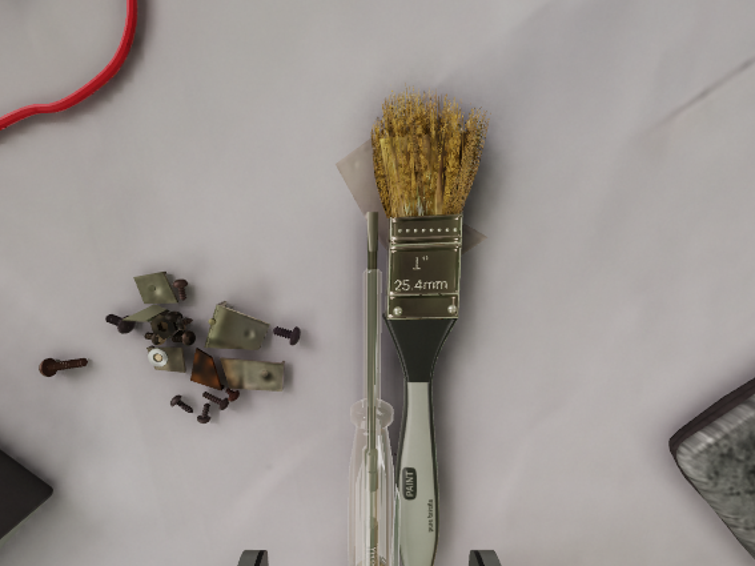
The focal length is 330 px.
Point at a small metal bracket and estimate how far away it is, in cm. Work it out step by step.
Location: (233, 336)
Edge pixels: (208, 321), (260, 347)
Span in pixels = sqrt((260 - 208)^2 + (347 - 321)^2) = 58 px
True span ≈ 2.2 cm
Distance from the camera = focal length * true span / span in pixels = 330 * 2.2 / 58 = 12.5 cm
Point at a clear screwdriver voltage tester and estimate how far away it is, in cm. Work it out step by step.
Location: (377, 550)
Edge pixels: (350, 410), (392, 410)
Span in pixels = 392 - 350 = 42 px
True span ≈ 1.6 cm
Distance from the camera = focal length * true span / span in pixels = 330 * 1.6 / 42 = 12.6 cm
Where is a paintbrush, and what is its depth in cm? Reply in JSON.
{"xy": [424, 240], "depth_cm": 11.0}
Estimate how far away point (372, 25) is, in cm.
10.9
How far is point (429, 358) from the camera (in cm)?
12.0
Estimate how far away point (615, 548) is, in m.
0.152
